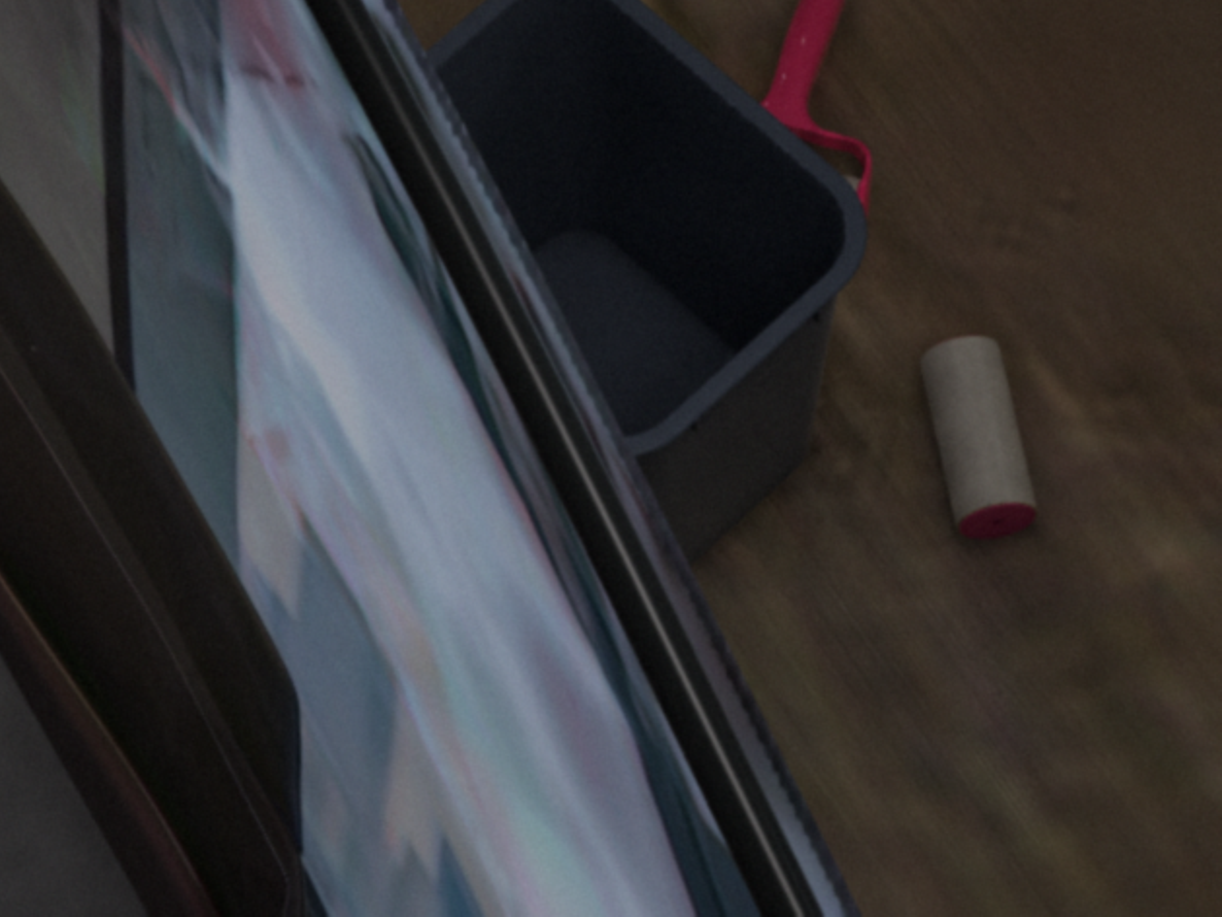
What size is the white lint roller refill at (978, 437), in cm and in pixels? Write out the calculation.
True size ≈ 10.7 cm
Edges: (956, 338), (1000, 535)
Apparent size = √((1000 - 956)² + (535 - 338)²) = 202 px
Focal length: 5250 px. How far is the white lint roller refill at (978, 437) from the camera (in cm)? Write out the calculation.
Depth = focal length × true size / apparent size = 5250 × 10.7 / 202 = 278.1 cm
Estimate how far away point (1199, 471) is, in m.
2.77
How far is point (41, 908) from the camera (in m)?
3.49
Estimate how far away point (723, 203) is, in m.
2.70
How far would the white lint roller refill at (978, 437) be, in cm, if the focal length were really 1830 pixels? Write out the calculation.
Depth = focal length × true size / apparent size = 1830 × 10.7 / 202 = 96.9 cm
